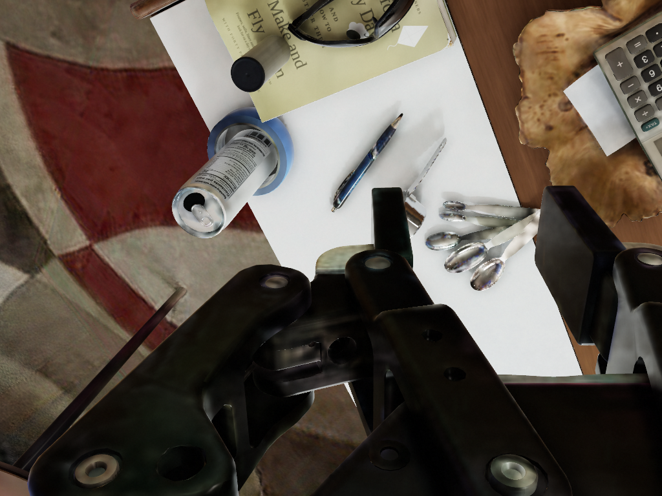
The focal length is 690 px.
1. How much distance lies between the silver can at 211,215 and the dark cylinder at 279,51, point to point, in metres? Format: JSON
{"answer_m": 0.166}
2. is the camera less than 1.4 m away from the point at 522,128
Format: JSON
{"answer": true}
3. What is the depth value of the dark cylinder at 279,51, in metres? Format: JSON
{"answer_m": 0.646}
